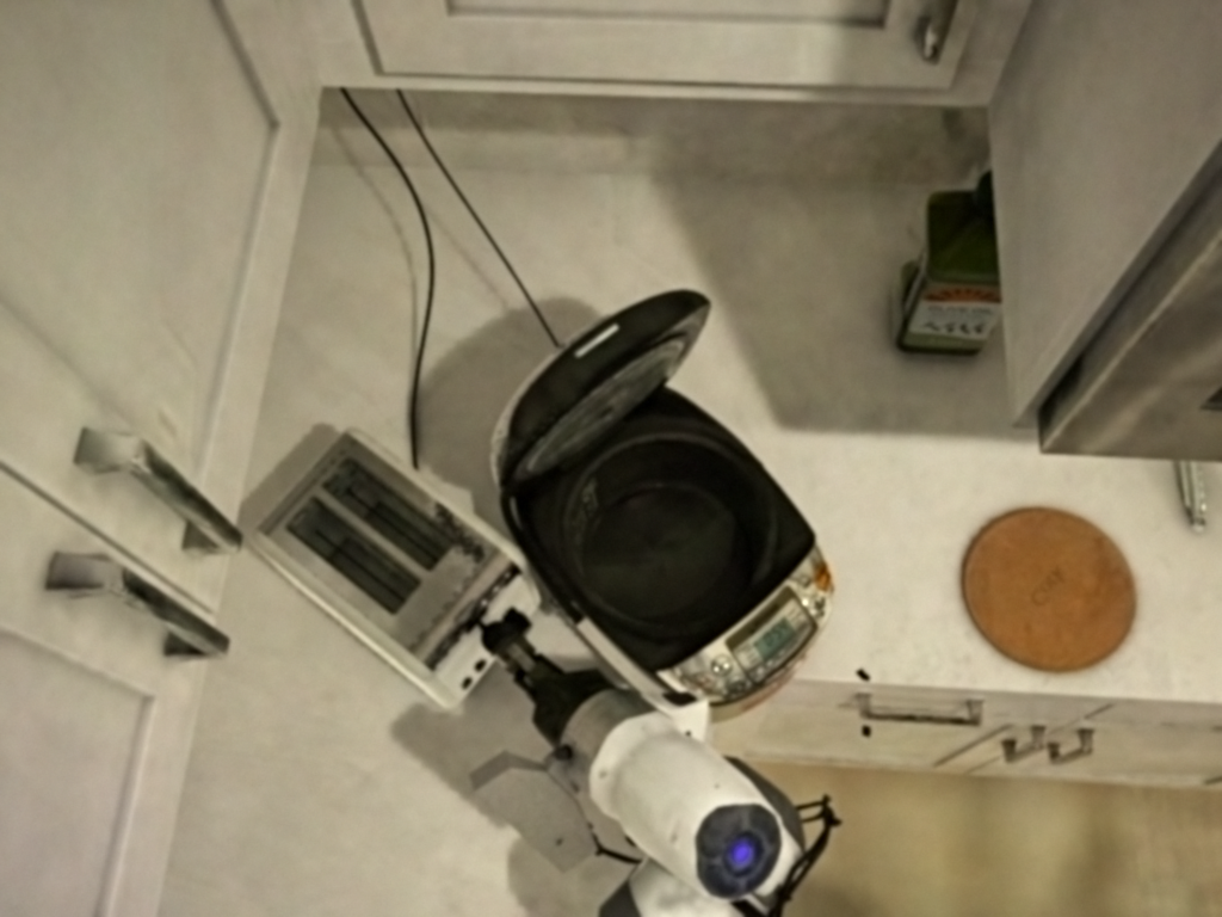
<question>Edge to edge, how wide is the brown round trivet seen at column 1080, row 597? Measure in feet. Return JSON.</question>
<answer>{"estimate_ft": 0.6}</answer>
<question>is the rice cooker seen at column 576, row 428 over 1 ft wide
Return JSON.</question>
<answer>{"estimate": false}</answer>
